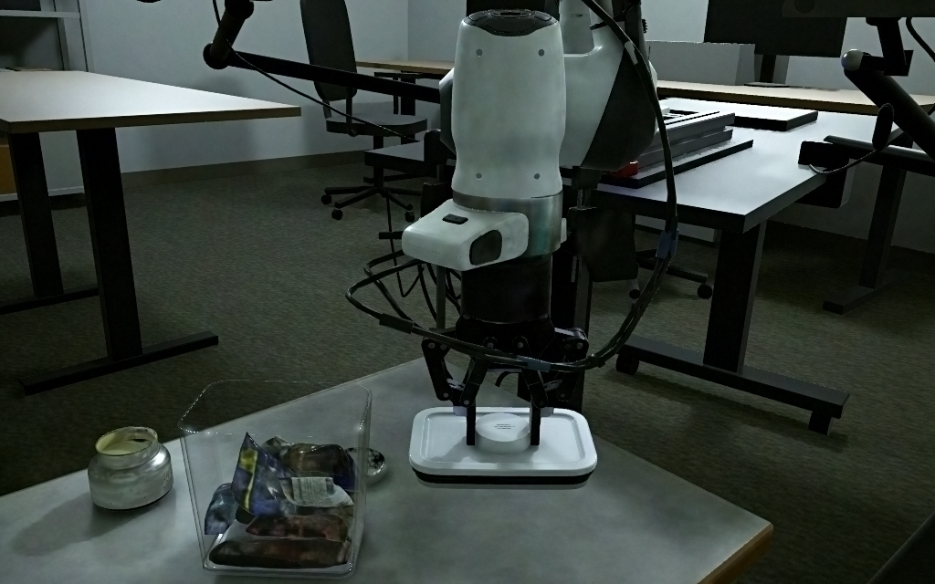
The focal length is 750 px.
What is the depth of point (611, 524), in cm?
76.8
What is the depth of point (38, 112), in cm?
149.7
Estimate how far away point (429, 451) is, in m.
0.649
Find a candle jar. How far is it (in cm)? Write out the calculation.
Position in the image: (142, 461)
Opposite edges: (123, 428), (135, 510)
Size in the image = √((135 - 123)² + (510 - 428)²) = 83 px
True size ≈ 9.0 cm
Distance from the camera = focal length · true size / size in the image = 750 · 9.0 / 83 = 81.3 cm
